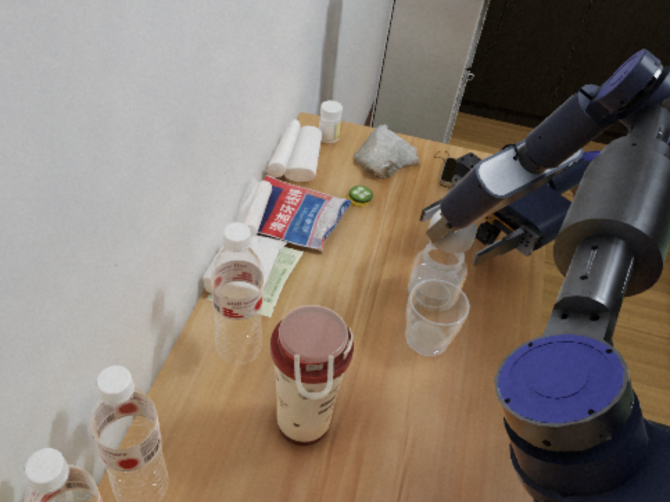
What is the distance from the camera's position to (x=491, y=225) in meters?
0.96

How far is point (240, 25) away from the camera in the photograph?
826mm

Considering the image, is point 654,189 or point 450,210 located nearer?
point 654,189

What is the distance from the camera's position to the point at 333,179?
44.77 inches

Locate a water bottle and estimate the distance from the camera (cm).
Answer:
[139, 479], 64.8 cm

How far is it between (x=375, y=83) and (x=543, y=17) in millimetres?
622

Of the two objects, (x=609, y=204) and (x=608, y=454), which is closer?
(x=608, y=454)

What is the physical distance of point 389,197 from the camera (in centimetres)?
111.7

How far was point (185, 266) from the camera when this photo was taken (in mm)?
844

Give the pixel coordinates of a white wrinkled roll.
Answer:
(248, 211)

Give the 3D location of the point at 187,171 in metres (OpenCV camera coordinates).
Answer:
(-0.175, -0.095, 0.769)

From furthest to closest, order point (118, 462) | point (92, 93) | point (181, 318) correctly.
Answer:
point (181, 318)
point (118, 462)
point (92, 93)

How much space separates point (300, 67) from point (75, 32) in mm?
761

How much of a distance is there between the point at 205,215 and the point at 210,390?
0.23 metres

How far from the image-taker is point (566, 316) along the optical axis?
42.7 centimetres

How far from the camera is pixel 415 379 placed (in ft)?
2.83

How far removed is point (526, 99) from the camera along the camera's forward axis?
256.4 cm

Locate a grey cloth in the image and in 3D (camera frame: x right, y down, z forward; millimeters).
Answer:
[397, 153], at (110, -173, 1166)

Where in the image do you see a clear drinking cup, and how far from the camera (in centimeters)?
(444, 311), 90.6 centimeters

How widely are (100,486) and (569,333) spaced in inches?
21.80

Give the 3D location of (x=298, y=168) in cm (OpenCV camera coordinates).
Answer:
(-6.1, -13.9, 110.1)
